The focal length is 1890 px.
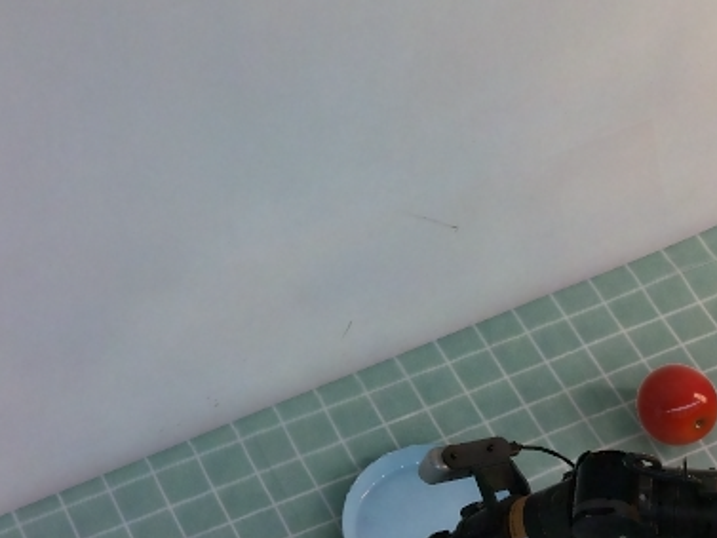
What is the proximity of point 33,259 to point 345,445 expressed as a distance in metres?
0.47

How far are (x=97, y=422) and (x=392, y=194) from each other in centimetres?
35.0

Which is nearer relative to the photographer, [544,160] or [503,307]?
[544,160]

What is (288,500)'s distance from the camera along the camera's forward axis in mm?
1835

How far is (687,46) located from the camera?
5.810 ft

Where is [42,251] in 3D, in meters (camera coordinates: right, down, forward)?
(-0.256, -0.014, 1.530)

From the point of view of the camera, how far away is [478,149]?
1.73 meters

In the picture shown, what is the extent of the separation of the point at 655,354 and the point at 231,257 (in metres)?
0.53

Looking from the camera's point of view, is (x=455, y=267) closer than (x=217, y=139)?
No

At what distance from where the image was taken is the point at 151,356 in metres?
1.72

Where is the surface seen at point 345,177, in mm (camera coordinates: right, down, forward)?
(-12, -80, 1660)

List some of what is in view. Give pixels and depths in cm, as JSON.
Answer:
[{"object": "red apple", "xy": [693, 413], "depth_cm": 185.3}]

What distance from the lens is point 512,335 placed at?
1.97 m

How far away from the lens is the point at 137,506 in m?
1.82

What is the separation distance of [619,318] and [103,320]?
1.994ft

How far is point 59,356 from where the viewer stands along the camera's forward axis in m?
1.65

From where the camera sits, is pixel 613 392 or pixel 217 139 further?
pixel 613 392

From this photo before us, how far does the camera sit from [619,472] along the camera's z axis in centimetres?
143.8
